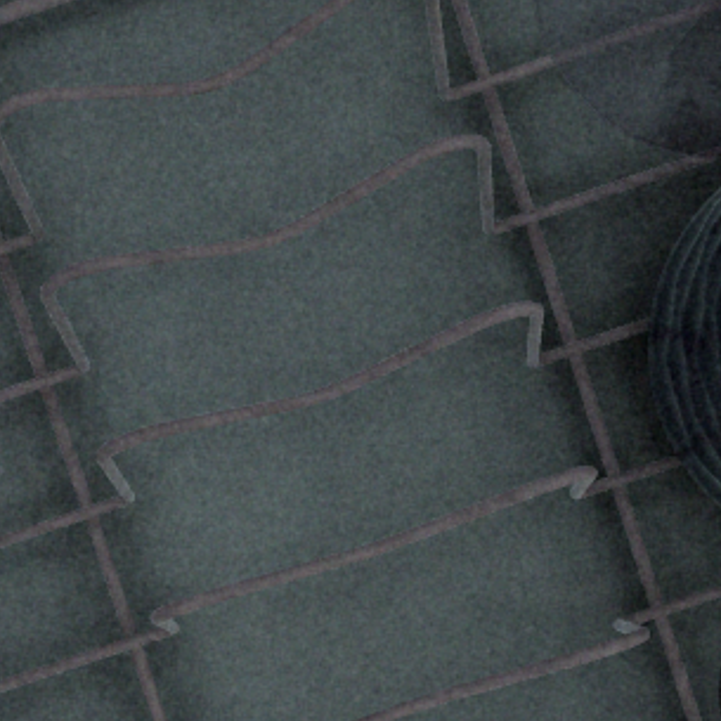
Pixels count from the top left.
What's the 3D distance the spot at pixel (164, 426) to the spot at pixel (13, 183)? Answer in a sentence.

The 3D distance between the spot at pixel (164, 426) and the spot at pixel (13, 183) comes to 2.5 in.

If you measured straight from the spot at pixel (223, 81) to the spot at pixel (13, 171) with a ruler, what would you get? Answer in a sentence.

A string stretched from the spot at pixel (223, 81) to the spot at pixel (13, 171) would measure 1.7 in.

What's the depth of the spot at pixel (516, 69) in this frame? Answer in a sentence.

The z-distance from the camera to the spot at pixel (516, 69) is 11.2 in.

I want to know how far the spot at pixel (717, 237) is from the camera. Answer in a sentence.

Relative to the camera, the spot at pixel (717, 237) sits at a depth of 9.9 in.

